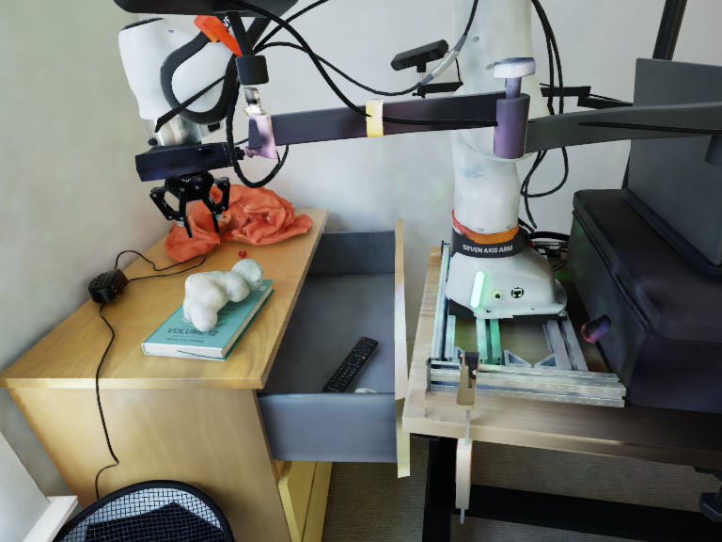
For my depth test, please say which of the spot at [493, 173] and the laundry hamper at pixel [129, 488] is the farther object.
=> laundry hamper at pixel [129, 488]
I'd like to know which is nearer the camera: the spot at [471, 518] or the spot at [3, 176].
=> spot at [3, 176]
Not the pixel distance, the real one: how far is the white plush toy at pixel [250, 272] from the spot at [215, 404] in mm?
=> 256
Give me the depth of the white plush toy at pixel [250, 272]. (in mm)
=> 833
